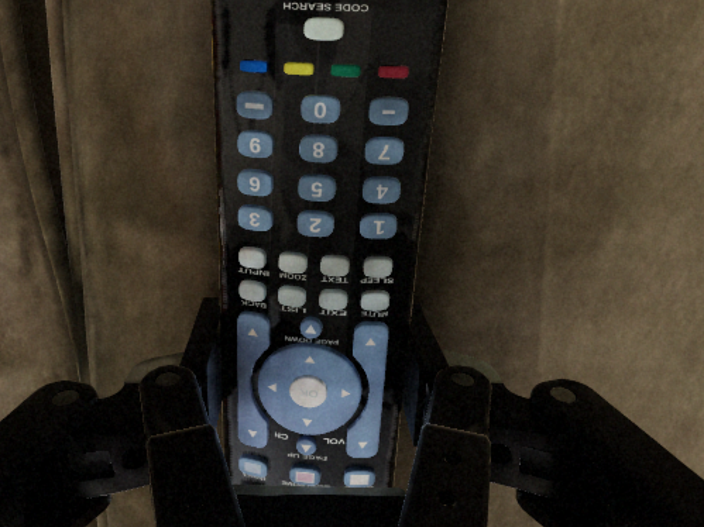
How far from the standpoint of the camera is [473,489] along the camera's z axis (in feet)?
0.302

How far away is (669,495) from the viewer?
99 mm

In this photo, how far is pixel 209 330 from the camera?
0.144 meters

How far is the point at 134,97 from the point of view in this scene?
14.6cm

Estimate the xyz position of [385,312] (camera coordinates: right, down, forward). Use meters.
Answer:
(0.008, 0.011, 0.142)

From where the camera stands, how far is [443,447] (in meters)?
0.100

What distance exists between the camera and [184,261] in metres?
0.164

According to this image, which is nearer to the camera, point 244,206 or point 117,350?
point 244,206

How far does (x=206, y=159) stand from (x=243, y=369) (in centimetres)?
5.5

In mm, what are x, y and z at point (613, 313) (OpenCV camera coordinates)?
(70, 13, 168)

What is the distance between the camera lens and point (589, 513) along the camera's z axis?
0.405 feet

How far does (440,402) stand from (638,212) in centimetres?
7.9

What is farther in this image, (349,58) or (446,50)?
(446,50)

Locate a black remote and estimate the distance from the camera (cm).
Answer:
[335, 31], 11.6 cm

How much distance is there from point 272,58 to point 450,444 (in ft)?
0.268

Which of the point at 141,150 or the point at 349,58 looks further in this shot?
the point at 141,150

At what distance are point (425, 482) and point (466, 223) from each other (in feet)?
0.257

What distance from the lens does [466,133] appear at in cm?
14.6
